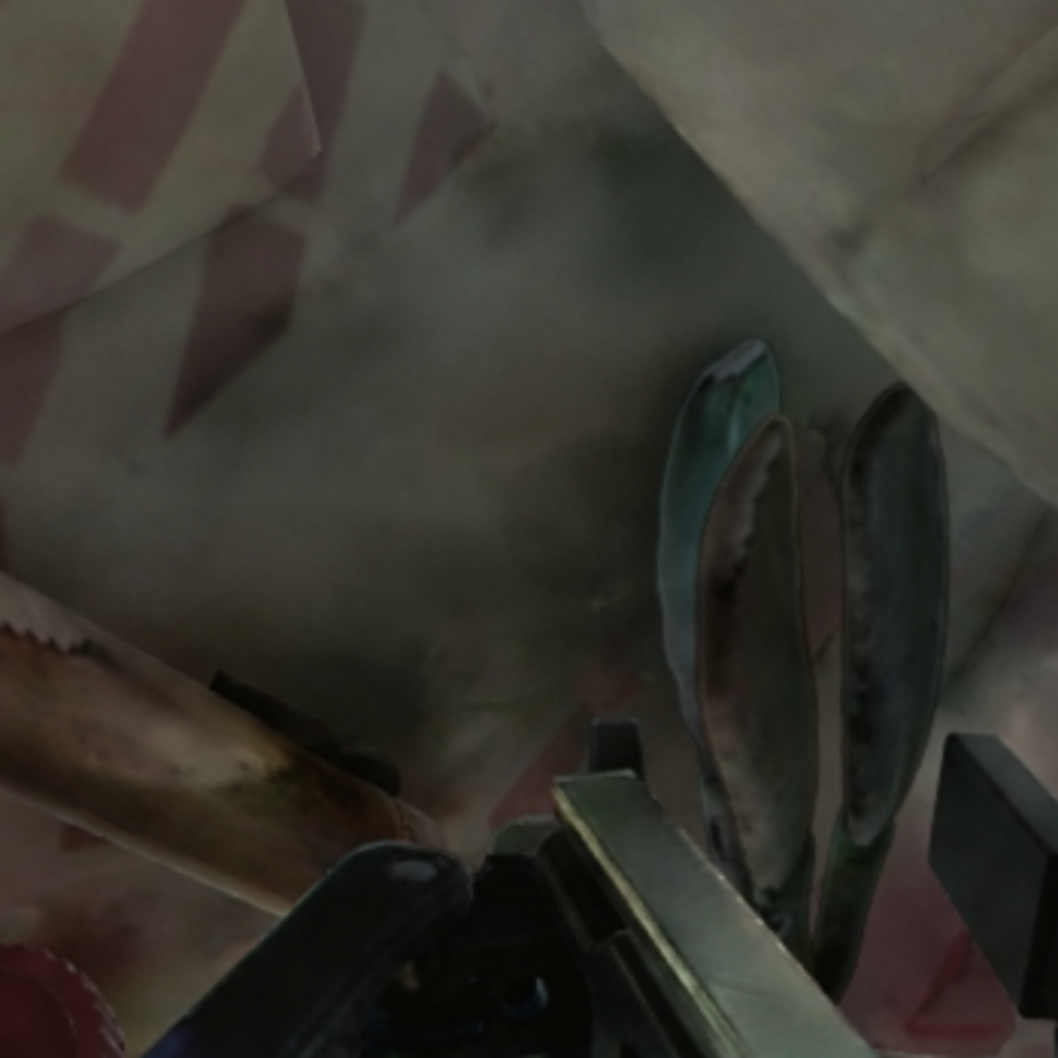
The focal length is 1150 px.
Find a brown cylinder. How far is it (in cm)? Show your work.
Location: (46, 716)
Edges: (106, 839), (184, 676)
Size in pixels = √((184 - 106)² + (839 - 676)²) = 181 px
Actual size ≈ 2.4 cm
Distance = focal length · actual size / size in pixels = 1150 · 2.4 / 181 = 15.2 cm
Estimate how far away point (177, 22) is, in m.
0.101
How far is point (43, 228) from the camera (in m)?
0.119
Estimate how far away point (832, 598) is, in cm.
23.3
